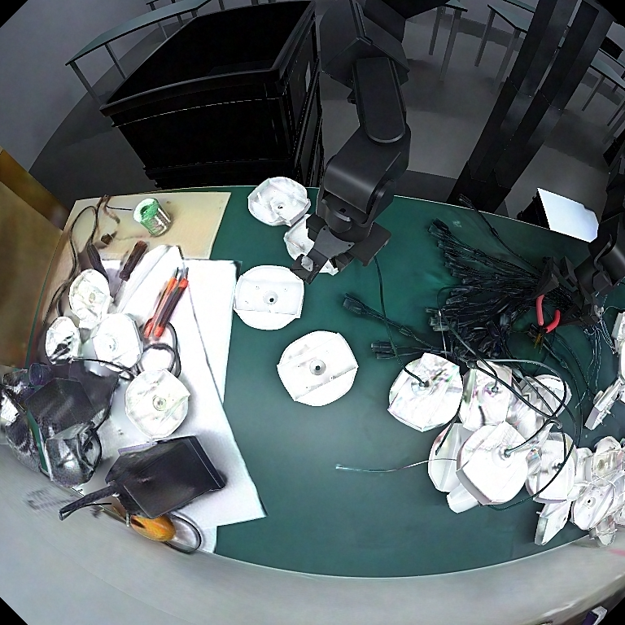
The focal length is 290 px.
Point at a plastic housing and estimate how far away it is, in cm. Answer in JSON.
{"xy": [338, 352], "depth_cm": 43.9}
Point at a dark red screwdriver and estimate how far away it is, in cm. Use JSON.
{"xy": [133, 257], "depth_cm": 50.1}
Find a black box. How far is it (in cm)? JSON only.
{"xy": [150, 473], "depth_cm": 33.7}
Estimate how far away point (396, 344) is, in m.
0.452
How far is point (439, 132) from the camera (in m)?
1.536
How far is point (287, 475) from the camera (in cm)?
40.5
